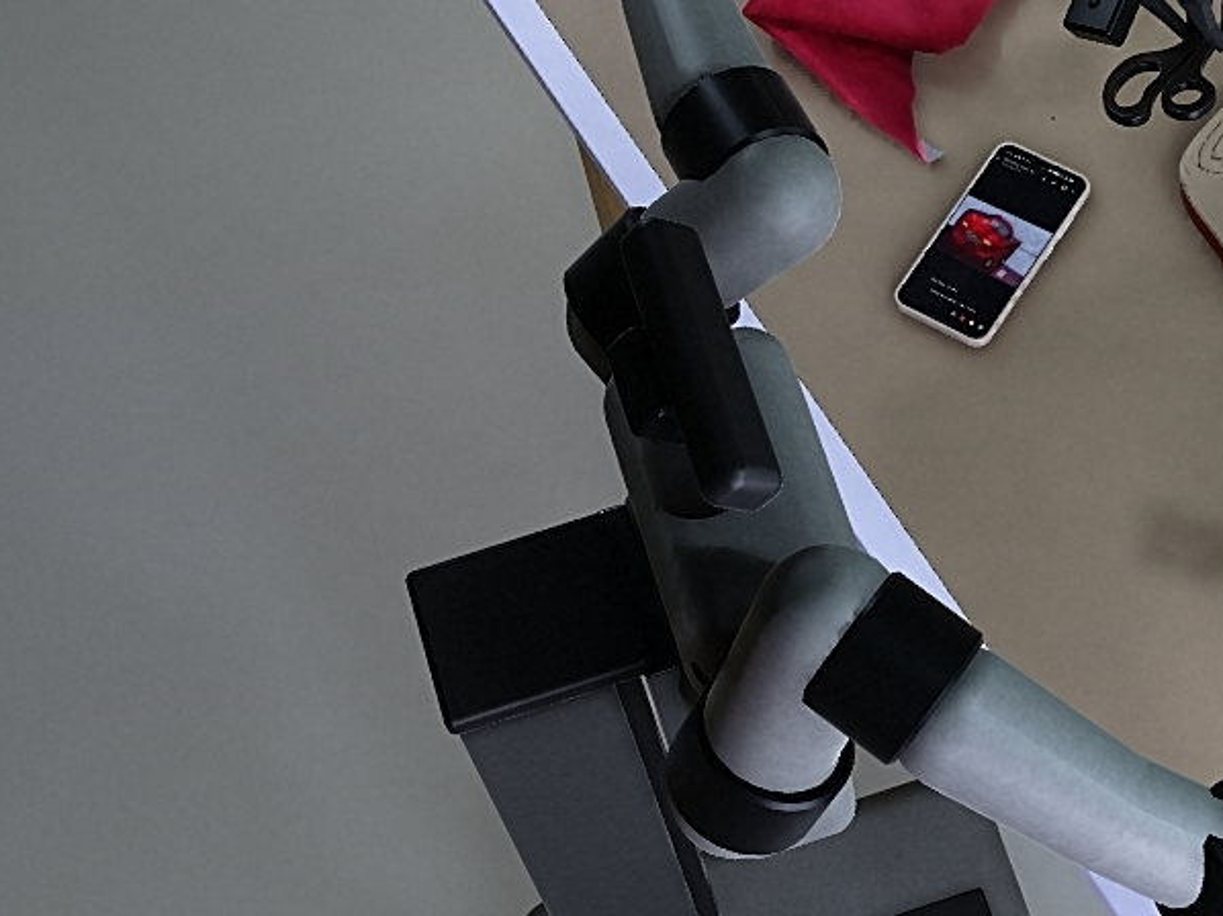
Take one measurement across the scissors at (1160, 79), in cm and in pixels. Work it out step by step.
Real size ≈ 6.9 cm
Endpoints: (1104, 86), (1203, 75)
Size in pixels = √((1203 - 1104)² + (86 - 75)²) = 100 px
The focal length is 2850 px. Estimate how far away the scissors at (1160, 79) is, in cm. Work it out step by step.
Distance = focal length · real size / size in pixels = 2850 · 6.9 / 100 = 196.7 cm
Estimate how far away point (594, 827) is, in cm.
190.2
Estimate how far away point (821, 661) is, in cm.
149.5
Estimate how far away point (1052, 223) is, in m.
2.091
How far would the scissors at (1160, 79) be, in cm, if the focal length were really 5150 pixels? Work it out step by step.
Distance = focal length · real size / size in pixels = 5150 · 6.9 / 100 = 355.4 cm
